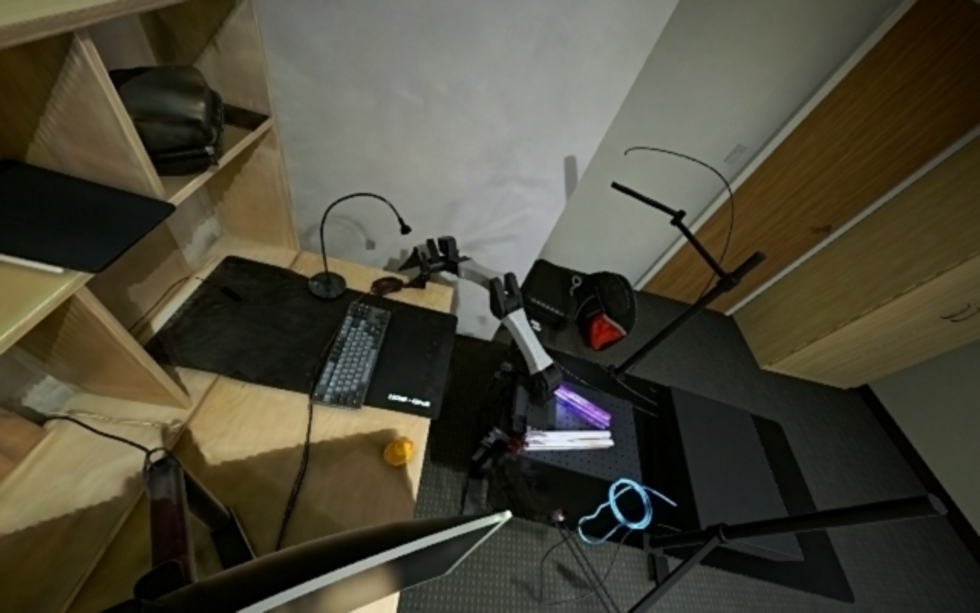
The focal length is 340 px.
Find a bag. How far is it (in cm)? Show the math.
Location: (604, 302)
Edges: (599, 271), (611, 347)
Size in the image = sqrt((611 - 599)**2 + (347 - 271)**2) = 77 px
Physical size ~ 53.3 cm
Distance from the camera = focal length * physical size / size in the image = 340 * 53.3 / 77 = 235.4 cm
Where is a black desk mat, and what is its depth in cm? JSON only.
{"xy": [280, 331], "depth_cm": 102.7}
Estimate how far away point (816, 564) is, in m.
1.11
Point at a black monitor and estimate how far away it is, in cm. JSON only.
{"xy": [314, 570], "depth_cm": 33.5}
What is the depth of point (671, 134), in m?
2.05
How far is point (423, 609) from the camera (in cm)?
131.4
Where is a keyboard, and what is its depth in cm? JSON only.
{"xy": [348, 363], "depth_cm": 99.7}
